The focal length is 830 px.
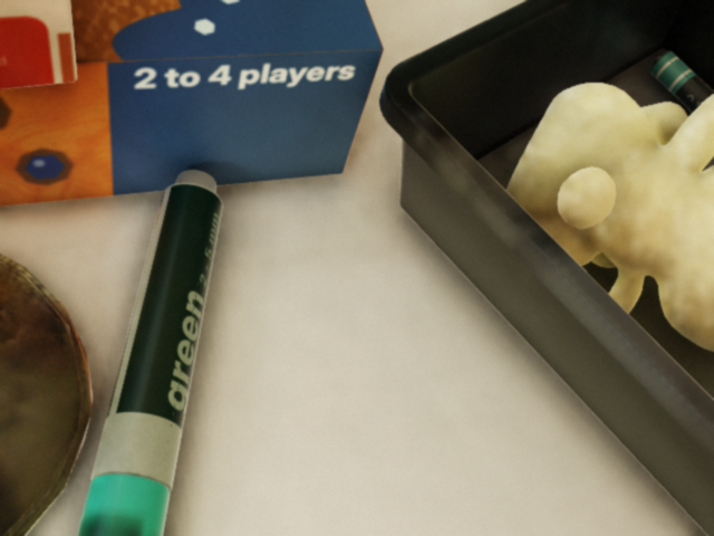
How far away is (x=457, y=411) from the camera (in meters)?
0.227

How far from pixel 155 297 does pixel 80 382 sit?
1.08 inches

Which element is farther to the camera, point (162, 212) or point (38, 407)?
point (162, 212)

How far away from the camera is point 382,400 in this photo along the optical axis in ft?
0.734

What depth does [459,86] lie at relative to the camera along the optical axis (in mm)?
234

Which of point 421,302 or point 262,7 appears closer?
point 262,7

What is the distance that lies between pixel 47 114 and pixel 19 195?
3.3cm

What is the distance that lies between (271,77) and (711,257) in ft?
0.395

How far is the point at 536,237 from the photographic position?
196 millimetres

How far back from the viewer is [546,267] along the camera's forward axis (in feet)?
0.642

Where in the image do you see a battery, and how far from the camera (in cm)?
(696, 92), 29.8 cm

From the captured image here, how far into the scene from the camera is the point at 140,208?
238 mm

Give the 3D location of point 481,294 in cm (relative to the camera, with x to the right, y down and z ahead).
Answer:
(3.7, 0.8, 24.9)

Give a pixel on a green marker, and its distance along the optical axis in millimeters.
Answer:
(181,222), 218 millimeters

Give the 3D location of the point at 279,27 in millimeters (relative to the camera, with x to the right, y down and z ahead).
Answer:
(-20, -61, 211)

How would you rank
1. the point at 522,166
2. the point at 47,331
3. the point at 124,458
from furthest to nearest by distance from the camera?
the point at 522,166 → the point at 47,331 → the point at 124,458

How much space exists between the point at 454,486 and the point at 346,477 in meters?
0.029

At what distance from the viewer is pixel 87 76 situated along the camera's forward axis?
0.195 meters

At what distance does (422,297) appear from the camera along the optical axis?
24.3cm
